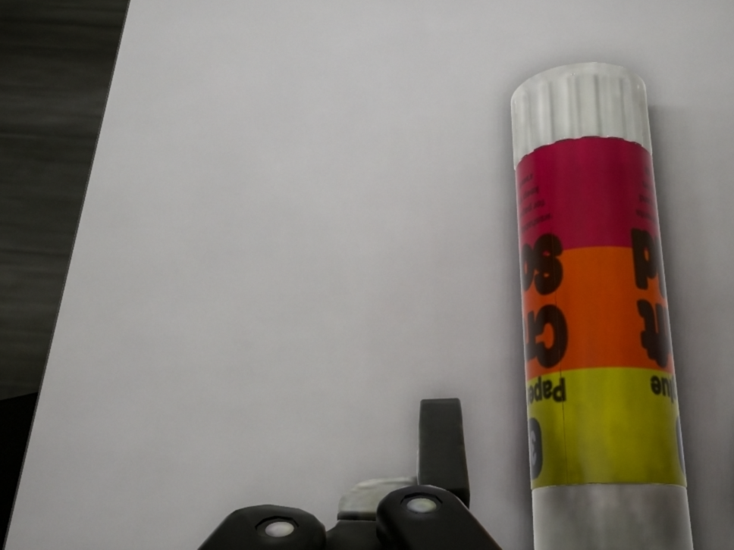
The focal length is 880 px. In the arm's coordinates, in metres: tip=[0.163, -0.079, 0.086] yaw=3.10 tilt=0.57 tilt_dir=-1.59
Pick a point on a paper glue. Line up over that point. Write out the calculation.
Paper glue: pixel (585, 260)
Going straight down, the gripper lands at: (576, 456)
Gap right in the picture ≈ -0.001 m
Gap up in the picture ≈ 0.035 m
Picture right, in the arm's axes = (cos(yaw), sin(yaw)) = (cos(3.10), sin(3.10)) = (-0.999, 0.042)
Picture up, in the arm's axes = (-sin(yaw), cos(yaw)) = (-0.042, -0.999)
Move = gap right × picture right + gap up × picture up = -0.001 × (-0.999, 0.042) + 0.035 × (-0.042, -0.999) = (0.000, -0.035) m
Goal = tip + move = (0.163, -0.079) + (0.000, -0.035) = (0.163, -0.114) m
Distance to move = √(0.000² + (-0.035)²) = 0.035 m
Lined up before moving (within 0.02 m)? 0.035 ≥ 0.02, so no
